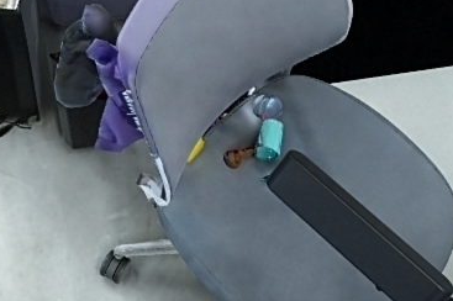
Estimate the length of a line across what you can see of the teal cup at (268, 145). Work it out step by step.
Physical size ≈ 8.1 cm
Edges: (264, 160), (277, 119)
Size in the image = √((277 - 264)² + (160 - 119)²) = 43 px
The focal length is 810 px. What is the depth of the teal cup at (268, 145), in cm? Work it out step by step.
Depth = focal length · physical size / size in the image = 810 · 8.1 / 43 = 152.6 cm
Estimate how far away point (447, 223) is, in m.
1.504
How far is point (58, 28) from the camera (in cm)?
218.2
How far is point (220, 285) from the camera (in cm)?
143.4
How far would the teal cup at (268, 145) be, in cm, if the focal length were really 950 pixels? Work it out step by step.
Depth = focal length · physical size / size in the image = 950 · 8.1 / 43 = 179.0 cm
